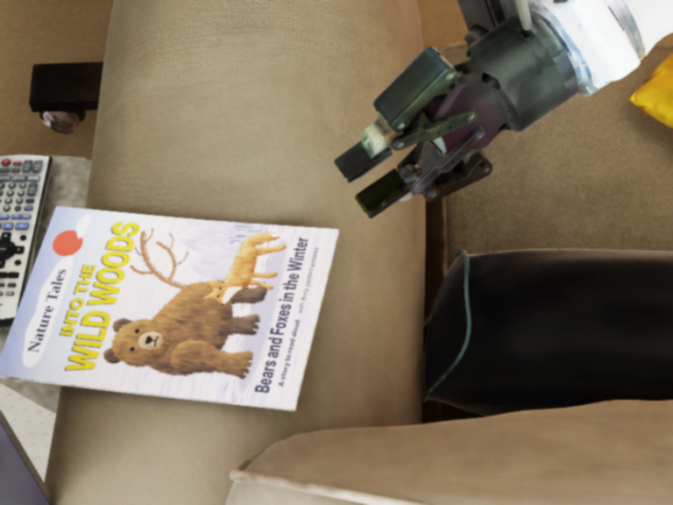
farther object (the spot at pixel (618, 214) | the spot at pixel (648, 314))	The spot at pixel (618, 214).
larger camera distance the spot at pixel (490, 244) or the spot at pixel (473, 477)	The spot at pixel (490, 244).
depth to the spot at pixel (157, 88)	101.2cm.
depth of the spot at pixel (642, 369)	101.9cm.
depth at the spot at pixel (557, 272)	102.5cm.
